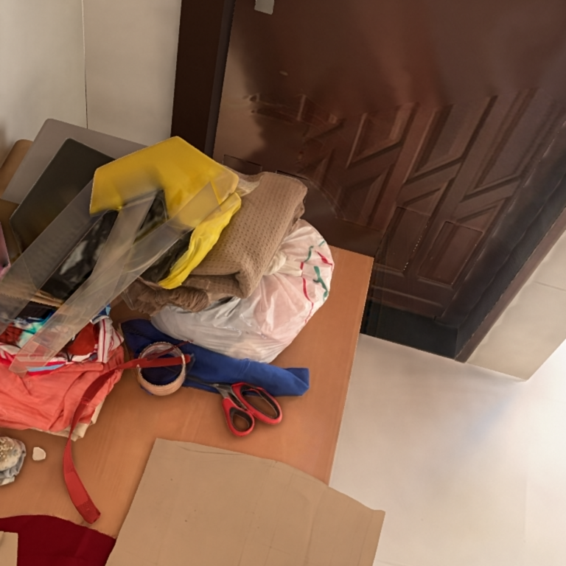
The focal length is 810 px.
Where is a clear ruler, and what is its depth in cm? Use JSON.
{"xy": [64, 326], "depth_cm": 117.3}
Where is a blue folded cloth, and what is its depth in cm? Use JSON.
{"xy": [198, 375], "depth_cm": 139.7}
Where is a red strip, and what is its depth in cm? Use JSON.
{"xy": [75, 483], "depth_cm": 128.4}
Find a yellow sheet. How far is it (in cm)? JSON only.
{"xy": [188, 168], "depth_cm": 137.2}
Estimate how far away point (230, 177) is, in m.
1.38
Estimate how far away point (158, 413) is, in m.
1.38
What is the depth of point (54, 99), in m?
1.75
